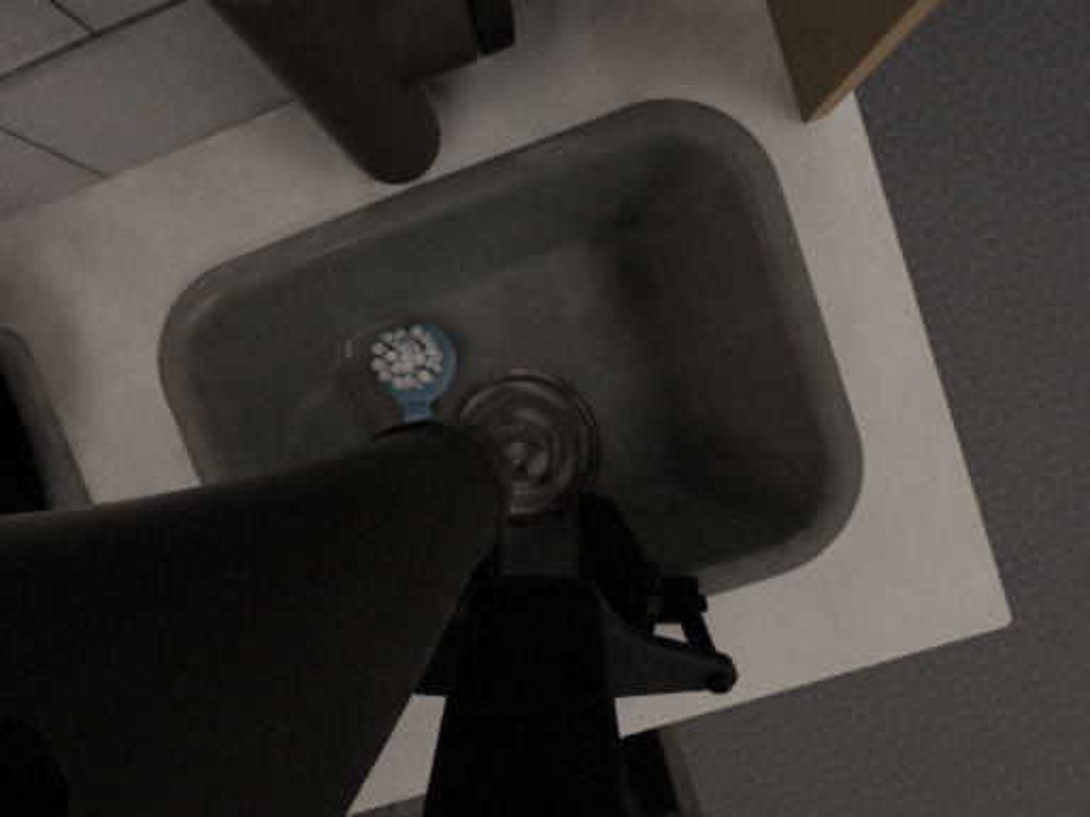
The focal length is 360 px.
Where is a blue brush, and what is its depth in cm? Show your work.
Position in the image: (405, 349)
Edges: (398, 328), (434, 399)
Size in pixels = sqrt((434 - 398)^2 + (399 - 328)^2) = 80 px
Real size: about 4.0 cm
Depth = focal length * real size / size in pixels = 360 * 4.0 / 80 = 18.0 cm
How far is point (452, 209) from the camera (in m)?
0.133
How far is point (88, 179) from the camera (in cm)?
13.9
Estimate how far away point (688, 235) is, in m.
0.161
